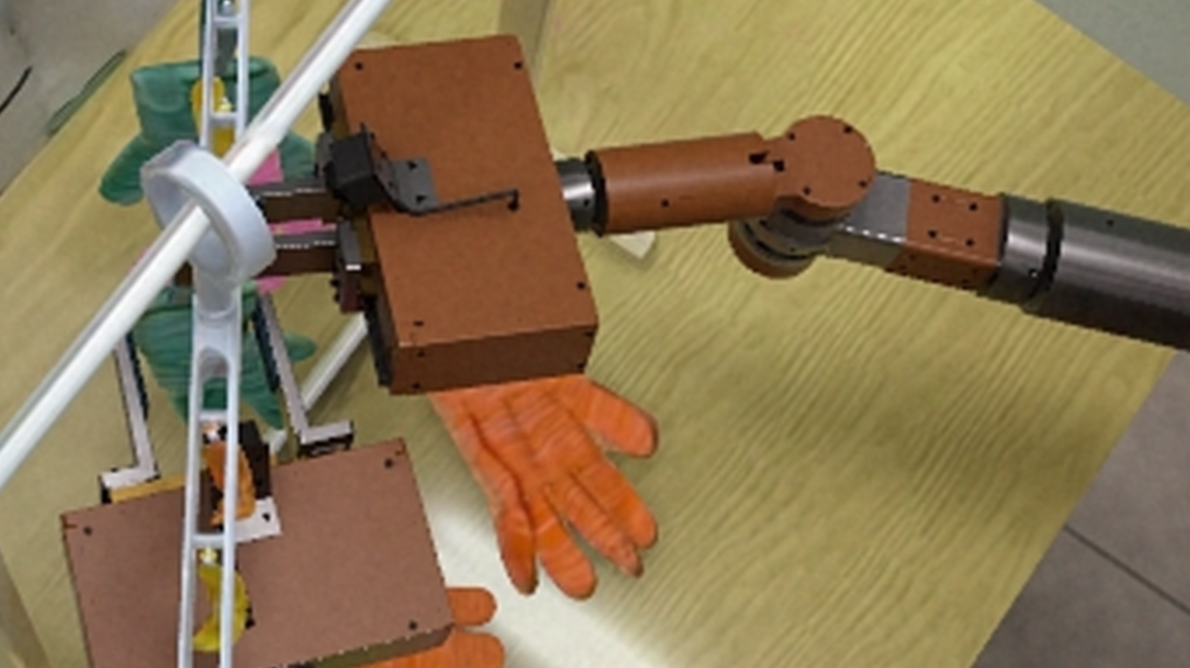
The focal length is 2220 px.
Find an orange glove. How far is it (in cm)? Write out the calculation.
Position in the image: (516, 480)
Edge pixels: (487, 505), (657, 430)
Size in the image = √((657 − 487)² + (505 − 430)²) = 186 px
Physical size ≈ 10.8 cm
Depth = focal length × physical size ÷ size in the image = 2220 × 10.8 ÷ 186 = 128.9 cm
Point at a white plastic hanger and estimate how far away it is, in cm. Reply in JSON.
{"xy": [236, 264], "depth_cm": 84.0}
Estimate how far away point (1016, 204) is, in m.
1.04
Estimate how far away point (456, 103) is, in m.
1.00
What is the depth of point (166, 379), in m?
1.07
